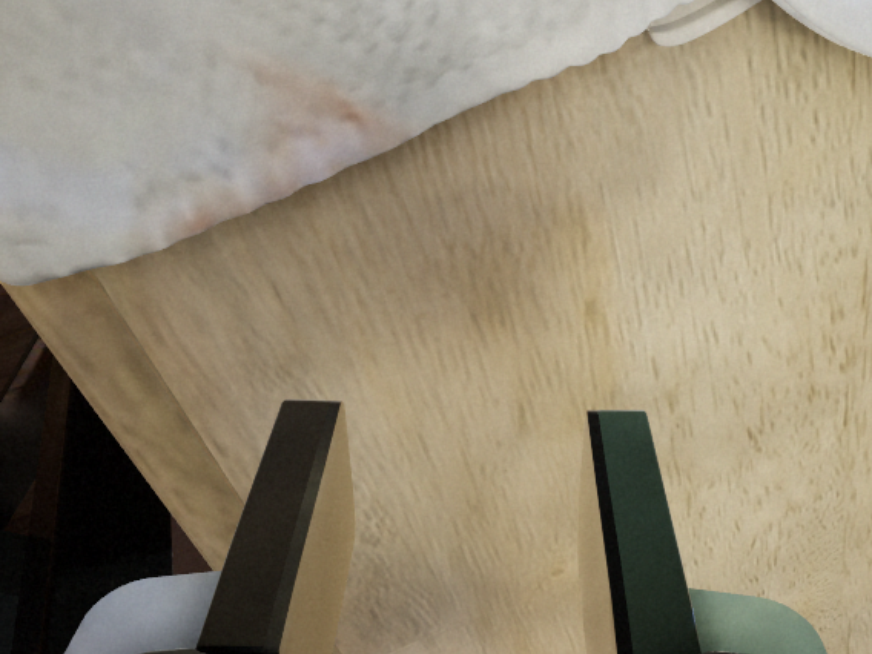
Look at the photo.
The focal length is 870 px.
Is the closest approach of the TCP's axis to the spot at 246,122 within 2.2 cm?
No.

Do we move right or left to line up with the spot at 558,174?
Right.

Is the spot at 797,321 rightward of where the gripper currently is?
Yes.

For the spot at 558,174, give the up-or-down offset from the gripper's boresight in the wrist image.
Up 0.7 cm.

How far should the end effector advance along its axis to be level with the spot at 246,122?
5.9 cm.

